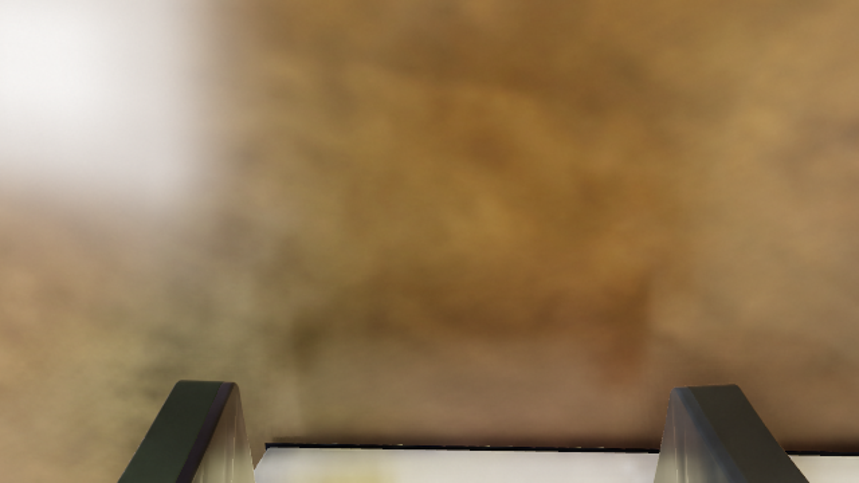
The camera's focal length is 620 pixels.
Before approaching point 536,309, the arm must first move 1.2 cm to the right and 1.1 cm up.
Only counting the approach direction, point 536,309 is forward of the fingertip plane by 1.1 cm.
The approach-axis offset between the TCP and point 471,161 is 1.2 cm.
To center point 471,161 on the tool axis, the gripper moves 0.2 cm to the right and 3.3 cm up.
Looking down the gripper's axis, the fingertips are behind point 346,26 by 1.2 cm.
